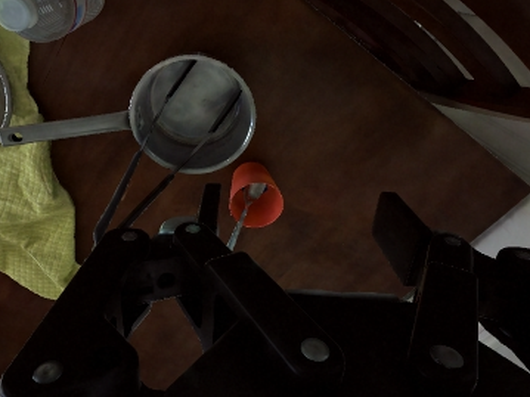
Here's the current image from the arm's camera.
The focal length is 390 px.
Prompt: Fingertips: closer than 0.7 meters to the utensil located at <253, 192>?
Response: Yes

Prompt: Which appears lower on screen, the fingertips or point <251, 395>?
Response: Point <251, 395>

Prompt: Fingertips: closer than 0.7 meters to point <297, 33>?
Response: Yes

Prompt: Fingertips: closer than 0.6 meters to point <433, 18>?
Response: Yes

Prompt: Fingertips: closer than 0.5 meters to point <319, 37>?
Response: Yes

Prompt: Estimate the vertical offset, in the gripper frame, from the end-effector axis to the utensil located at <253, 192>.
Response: Down by 0.168 meters

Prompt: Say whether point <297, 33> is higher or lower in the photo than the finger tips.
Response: Higher

